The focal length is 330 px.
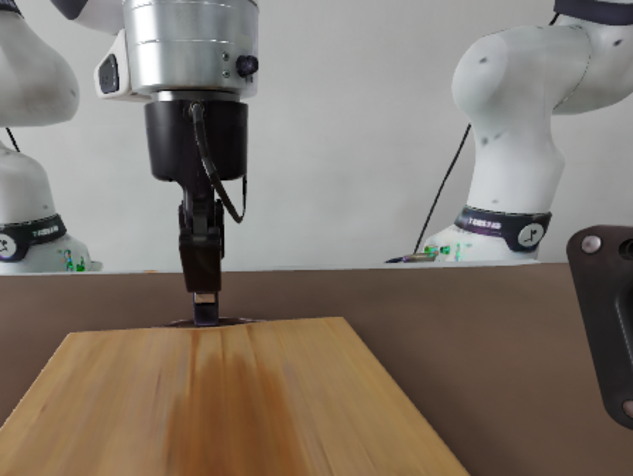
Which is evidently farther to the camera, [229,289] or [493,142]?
[493,142]

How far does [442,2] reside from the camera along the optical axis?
3.289ft

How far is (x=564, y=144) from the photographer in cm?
119.1

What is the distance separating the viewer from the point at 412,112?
1.054 metres

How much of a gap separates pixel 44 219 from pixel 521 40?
0.722 m

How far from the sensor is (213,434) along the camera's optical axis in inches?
6.14

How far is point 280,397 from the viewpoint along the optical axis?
7.56 inches

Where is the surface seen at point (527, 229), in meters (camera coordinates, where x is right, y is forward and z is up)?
(0.292, 0.616, -0.002)

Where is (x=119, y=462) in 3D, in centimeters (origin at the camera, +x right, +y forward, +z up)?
(-9.8, 12.8, -11.2)

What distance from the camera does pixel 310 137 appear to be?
0.996 meters

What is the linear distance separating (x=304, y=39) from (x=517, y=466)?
3.192 ft

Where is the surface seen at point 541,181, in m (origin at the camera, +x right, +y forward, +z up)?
(0.298, 0.605, 0.068)

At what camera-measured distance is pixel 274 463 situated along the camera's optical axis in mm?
147

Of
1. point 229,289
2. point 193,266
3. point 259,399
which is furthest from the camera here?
point 229,289

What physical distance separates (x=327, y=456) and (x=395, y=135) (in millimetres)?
990

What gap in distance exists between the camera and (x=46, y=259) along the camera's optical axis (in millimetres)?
445

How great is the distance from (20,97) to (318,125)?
720 millimetres

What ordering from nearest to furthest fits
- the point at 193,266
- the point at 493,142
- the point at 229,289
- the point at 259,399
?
1. the point at 259,399
2. the point at 193,266
3. the point at 229,289
4. the point at 493,142

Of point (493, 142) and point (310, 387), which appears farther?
point (493, 142)

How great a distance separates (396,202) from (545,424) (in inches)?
35.90

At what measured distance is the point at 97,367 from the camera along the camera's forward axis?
18.9 centimetres

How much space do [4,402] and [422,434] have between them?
26.1 centimetres

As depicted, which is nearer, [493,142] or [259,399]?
[259,399]
